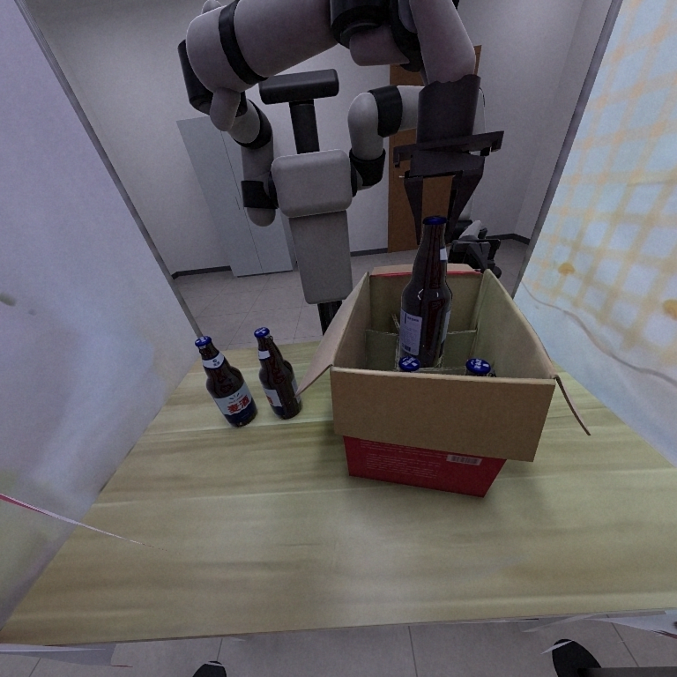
Operator: Which one's nearer, the cardboard bottle crate at 462,422 or the brown beer bottle at 435,296?
[1] the cardboard bottle crate [2] the brown beer bottle
Robot: [1] the cardboard bottle crate
Operator: the depth at the spot at 483,481?
[1] 0.348 m [2] 0.181 m
Robot: [1] 0.348 m
Operator: how far the cardboard bottle crate at 462,422 from the brown beer bottle at 435,296
[1] 0.160 m [2] 0.330 m [3] 0.078 m [4] 0.038 m
Robot: [1] 0.160 m
Operator: What's the straight distance from the spot at 278,78 over to the spot at 483,481?
[1] 1.246 m [2] 0.870 m
Robot: [2] 0.870 m
